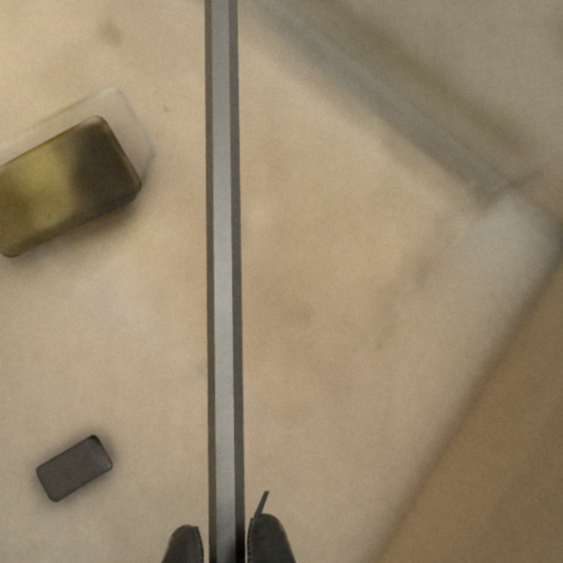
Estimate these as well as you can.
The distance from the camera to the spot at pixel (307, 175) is 40 centimeters.
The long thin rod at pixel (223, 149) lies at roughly 11 centimeters from the camera.
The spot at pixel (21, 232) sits 31 centimeters from the camera.
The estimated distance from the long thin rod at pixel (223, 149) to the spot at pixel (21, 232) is 23 centimeters.
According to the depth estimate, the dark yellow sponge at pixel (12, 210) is 31 centimeters from the camera.
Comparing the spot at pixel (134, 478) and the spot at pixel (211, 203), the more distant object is the spot at pixel (134, 478).
